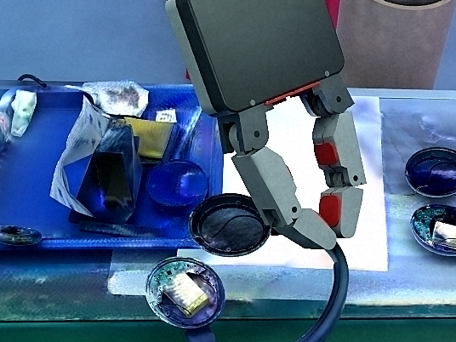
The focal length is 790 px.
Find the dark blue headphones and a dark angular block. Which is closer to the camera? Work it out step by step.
Dark blue headphones: at (179, 283), depth ≈ 74.1 cm
Dark angular block: at (119, 145), depth ≈ 85.5 cm
Compare the depths: 74.1 < 85.5
Closer to the camera: dark blue headphones
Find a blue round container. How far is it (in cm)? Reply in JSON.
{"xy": [185, 178], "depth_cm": 88.1}
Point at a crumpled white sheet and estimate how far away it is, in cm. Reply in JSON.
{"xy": [105, 99], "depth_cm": 94.9}
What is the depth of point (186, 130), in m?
0.966
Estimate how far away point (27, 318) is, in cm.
80.2
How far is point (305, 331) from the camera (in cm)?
82.9
